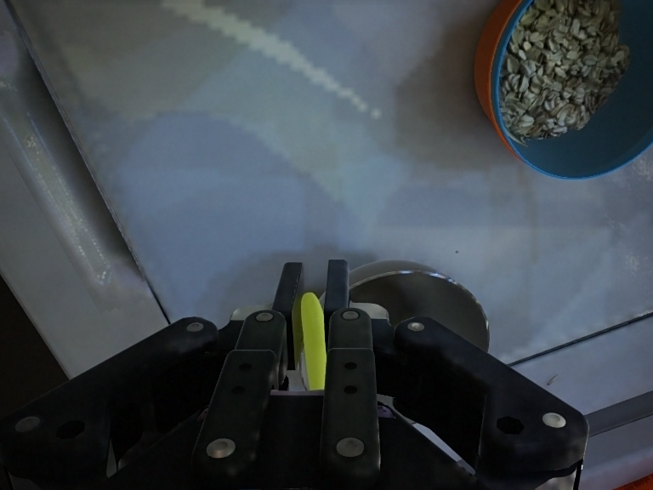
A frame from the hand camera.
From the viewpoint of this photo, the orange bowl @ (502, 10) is 12.9 inches away.
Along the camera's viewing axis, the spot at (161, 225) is 15.3 inches out.
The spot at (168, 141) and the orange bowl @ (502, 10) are 8.0 inches apart.
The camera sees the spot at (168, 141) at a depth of 14.3 inches.
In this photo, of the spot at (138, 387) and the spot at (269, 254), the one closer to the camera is the spot at (138, 387).
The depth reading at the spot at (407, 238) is 16.2 inches.
